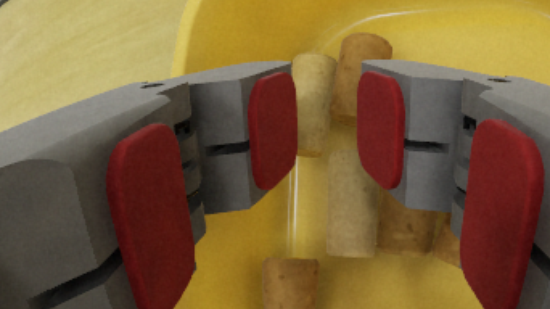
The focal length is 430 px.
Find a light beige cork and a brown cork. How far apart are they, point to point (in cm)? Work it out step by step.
Light beige cork: at (352, 216), depth ≈ 15.2 cm
Brown cork: at (296, 287), depth ≈ 15.3 cm
Difference in the image plane ≈ 3.3 cm
Depth difference = 15.3 − 15.2 = 0.1 cm
Total distance = √(difference in the image plane² + depth difference²) = √(3.3² + 0.1²) = 3.3 cm
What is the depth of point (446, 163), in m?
0.103
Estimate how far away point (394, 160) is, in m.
0.107
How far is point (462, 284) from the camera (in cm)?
15.4
